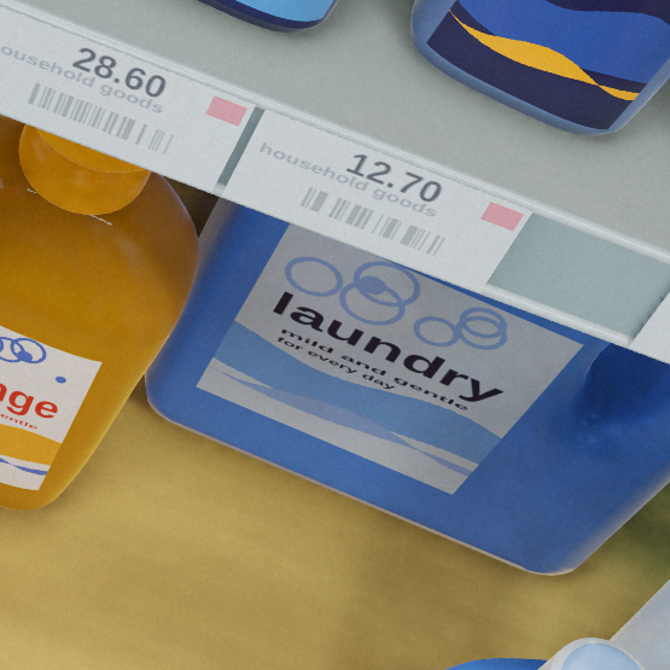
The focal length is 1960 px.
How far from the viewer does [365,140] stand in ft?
1.21

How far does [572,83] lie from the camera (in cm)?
37.2

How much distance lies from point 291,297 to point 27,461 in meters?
0.10

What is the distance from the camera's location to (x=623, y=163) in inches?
15.33

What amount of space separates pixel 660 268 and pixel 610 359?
27.3 centimetres

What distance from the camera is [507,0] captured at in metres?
0.36

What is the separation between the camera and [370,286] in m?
0.60

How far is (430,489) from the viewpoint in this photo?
0.69 meters

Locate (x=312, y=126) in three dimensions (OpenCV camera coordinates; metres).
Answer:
(-0.004, -0.039, 0.365)

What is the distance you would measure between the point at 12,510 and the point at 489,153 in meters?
0.34

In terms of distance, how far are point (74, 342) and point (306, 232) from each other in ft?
0.26

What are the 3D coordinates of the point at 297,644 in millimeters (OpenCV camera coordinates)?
(-13, 106, 679)

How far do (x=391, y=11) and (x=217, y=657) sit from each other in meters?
0.33

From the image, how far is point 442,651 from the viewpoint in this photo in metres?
0.70

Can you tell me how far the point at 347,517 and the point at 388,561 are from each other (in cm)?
2.2

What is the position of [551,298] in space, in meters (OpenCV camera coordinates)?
(0.043, -0.007, 0.393)

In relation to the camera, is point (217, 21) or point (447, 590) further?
point (447, 590)

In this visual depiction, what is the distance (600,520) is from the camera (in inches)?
26.50

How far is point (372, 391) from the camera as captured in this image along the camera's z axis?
25.44 inches
